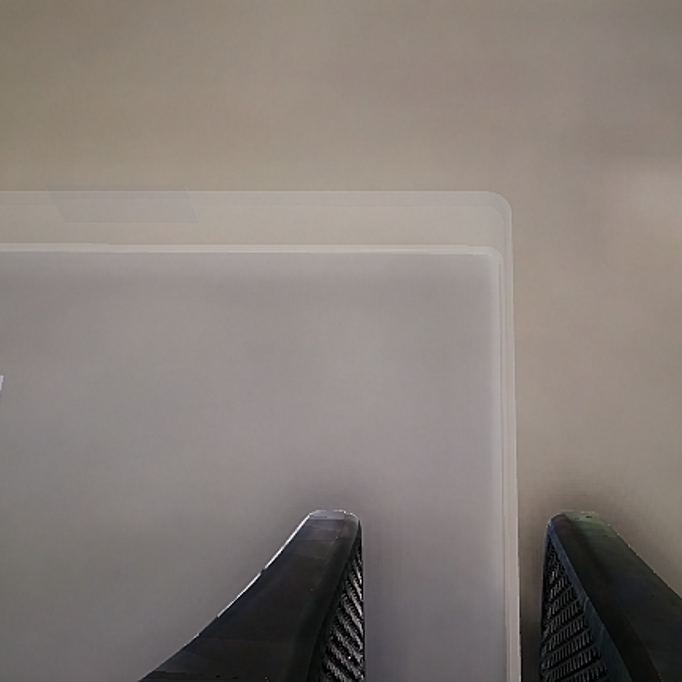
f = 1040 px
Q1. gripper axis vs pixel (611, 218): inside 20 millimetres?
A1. no

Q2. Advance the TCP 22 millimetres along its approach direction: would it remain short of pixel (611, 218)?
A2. yes

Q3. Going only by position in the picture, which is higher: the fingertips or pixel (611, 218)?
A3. pixel (611, 218)

